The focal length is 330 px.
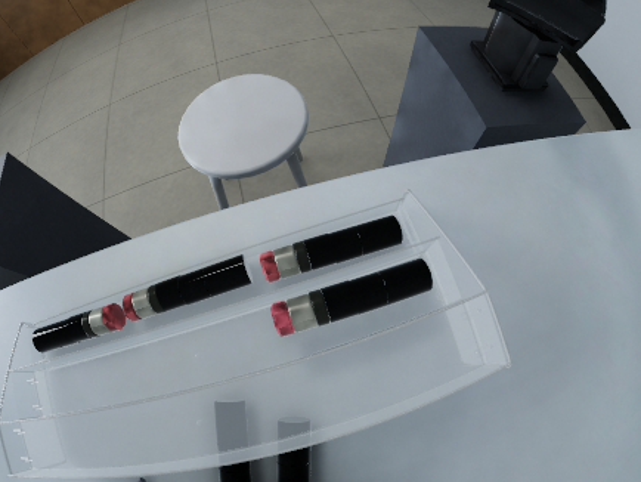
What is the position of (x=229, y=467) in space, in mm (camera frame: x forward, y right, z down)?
(142, -47, 121)

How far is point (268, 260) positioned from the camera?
0.177 m

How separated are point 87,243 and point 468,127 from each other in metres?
0.511

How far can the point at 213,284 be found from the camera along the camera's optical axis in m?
0.174

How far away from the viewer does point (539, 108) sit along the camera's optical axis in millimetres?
247

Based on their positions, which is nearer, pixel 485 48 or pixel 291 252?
pixel 291 252

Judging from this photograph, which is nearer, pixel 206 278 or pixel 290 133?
pixel 206 278

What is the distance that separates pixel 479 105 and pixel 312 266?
20.3cm

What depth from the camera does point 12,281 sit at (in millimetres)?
262

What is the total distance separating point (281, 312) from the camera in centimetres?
15.1

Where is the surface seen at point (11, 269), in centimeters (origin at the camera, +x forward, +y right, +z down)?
(23.9, -33.0, 2.4)

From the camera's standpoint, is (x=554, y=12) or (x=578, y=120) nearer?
(x=554, y=12)

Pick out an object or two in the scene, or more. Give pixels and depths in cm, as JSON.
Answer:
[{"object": "black lipstick", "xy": [191, 283], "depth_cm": 17.3}, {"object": "stool", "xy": [225, 124], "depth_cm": 71.5}]

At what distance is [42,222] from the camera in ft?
1.008

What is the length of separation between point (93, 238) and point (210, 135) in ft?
1.256

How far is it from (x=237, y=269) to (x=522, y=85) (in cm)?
28.5

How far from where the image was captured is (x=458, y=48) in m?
0.270

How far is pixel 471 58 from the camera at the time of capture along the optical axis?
266 millimetres
